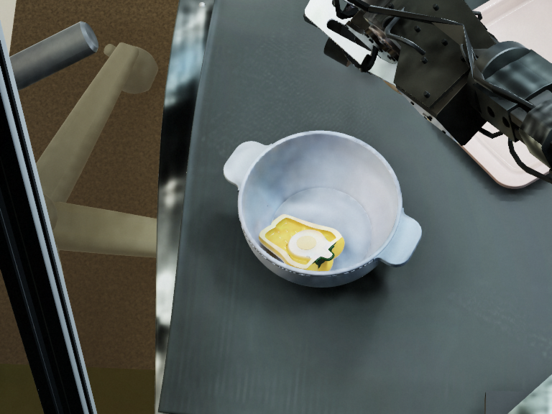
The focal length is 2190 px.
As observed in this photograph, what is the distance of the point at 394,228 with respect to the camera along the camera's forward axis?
1596mm

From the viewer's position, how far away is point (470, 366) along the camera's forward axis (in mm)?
1604

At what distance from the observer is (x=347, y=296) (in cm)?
163.3

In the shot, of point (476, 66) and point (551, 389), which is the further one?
point (551, 389)

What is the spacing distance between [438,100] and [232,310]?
40.0cm

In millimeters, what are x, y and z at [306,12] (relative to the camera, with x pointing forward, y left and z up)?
(1476, -21, 131)

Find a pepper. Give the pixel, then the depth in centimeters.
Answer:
(293,244), 162.3 centimeters

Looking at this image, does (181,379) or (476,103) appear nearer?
(476,103)

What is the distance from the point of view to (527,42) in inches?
67.97

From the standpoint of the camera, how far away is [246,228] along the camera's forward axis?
159.9 cm

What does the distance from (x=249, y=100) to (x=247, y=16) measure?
3.06 inches

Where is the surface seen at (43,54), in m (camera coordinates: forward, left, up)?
(1.506, 0.160, 0.105)

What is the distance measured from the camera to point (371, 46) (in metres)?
1.399

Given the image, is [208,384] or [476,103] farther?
[208,384]

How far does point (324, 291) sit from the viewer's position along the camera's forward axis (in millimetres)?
1635

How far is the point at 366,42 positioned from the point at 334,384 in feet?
1.004

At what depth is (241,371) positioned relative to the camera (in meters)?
1.607

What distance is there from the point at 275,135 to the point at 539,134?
1.655 ft

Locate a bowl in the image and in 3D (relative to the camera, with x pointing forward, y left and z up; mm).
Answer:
(274, 187), at (1657, 1, 15)
